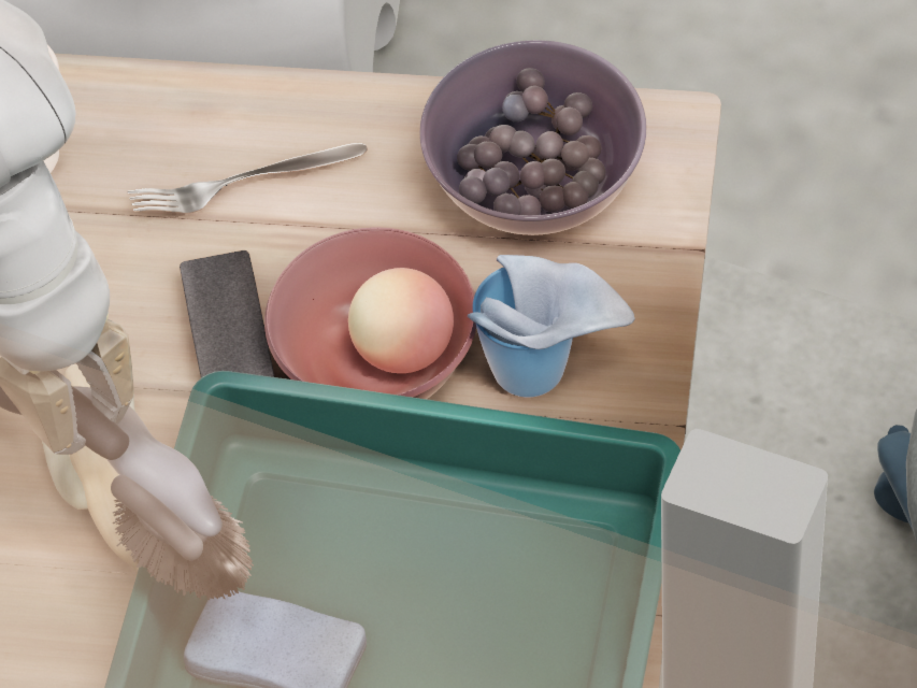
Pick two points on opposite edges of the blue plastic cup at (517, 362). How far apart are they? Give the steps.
Real size ≈ 5.6 cm
Edge pixels: (487, 358), (564, 369)
Size in pixels = √((564 − 487)² + (369 − 358)²) = 78 px
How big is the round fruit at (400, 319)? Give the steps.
Real size ≈ 7.3 cm
Edge pixels: (363, 357), (437, 283)
Size in pixels = √((437 − 363)² + (357 − 283)²) = 105 px
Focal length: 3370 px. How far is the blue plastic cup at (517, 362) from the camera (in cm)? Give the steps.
Distance = focal length × real size / size in pixels = 3370 × 5.6 / 78 = 241.9 cm
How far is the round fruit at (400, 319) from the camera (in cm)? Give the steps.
Distance = focal length × real size / size in pixels = 3370 × 7.3 / 105 = 234.3 cm
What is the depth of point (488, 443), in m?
2.291
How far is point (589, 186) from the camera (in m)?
2.426
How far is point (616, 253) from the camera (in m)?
2.429
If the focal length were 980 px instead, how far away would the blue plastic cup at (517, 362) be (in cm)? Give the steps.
Distance = focal length × real size / size in pixels = 980 × 5.6 / 78 = 70.4 cm
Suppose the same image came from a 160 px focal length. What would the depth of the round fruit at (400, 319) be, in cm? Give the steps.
Distance = focal length × real size / size in pixels = 160 × 7.3 / 105 = 11.1 cm
